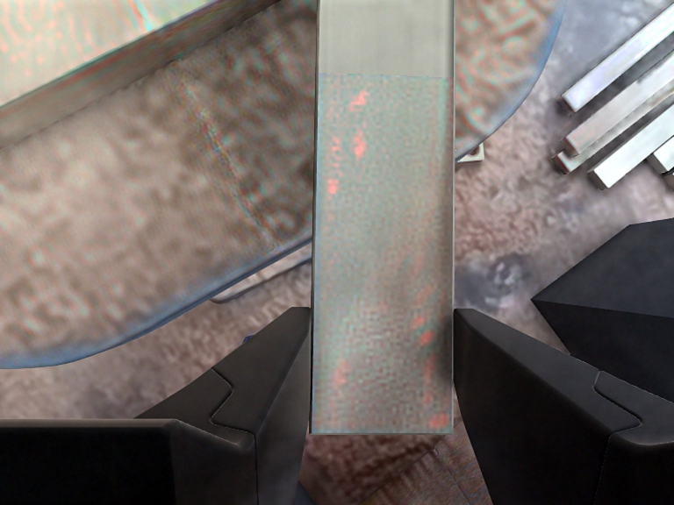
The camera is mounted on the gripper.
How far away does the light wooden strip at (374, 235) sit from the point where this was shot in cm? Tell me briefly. 10.6 cm or so.
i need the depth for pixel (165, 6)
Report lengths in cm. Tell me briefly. Roughly 13.5 cm.
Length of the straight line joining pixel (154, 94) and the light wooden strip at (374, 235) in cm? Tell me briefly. Best guess: 8.6 cm.
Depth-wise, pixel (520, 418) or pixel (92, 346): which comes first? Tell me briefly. Looks like pixel (520, 418).
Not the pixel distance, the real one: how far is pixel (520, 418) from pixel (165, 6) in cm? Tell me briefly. They're about 12.3 cm apart.
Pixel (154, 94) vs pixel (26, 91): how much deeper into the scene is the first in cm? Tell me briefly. Approximately 2.0 cm.
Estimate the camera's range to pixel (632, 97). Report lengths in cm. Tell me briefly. About 57.9 cm from the camera.
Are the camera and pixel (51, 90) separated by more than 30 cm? No
